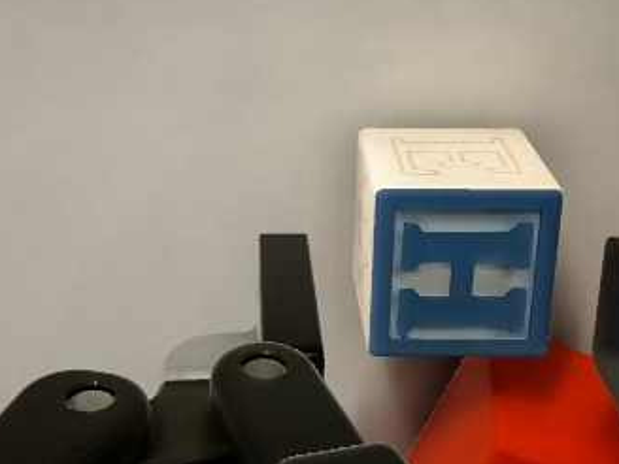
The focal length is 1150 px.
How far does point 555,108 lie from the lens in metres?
0.204

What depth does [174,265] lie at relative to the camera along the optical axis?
0.214m

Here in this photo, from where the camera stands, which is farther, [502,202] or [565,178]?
[565,178]

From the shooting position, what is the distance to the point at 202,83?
20.0cm

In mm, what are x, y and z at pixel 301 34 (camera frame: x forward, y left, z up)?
(197, 1, 34)

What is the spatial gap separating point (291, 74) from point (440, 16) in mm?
28

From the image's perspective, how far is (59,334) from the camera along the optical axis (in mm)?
219

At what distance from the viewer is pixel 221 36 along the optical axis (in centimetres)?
19.7

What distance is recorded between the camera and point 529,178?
0.594 feet

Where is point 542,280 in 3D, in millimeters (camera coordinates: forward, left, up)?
(183, -37, -8)

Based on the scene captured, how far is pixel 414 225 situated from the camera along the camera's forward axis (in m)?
0.178

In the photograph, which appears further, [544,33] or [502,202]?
[544,33]

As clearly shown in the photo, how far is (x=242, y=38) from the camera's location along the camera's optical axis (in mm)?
197

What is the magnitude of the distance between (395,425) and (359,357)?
0.67 inches

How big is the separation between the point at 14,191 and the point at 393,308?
0.240ft

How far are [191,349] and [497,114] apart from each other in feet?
0.286
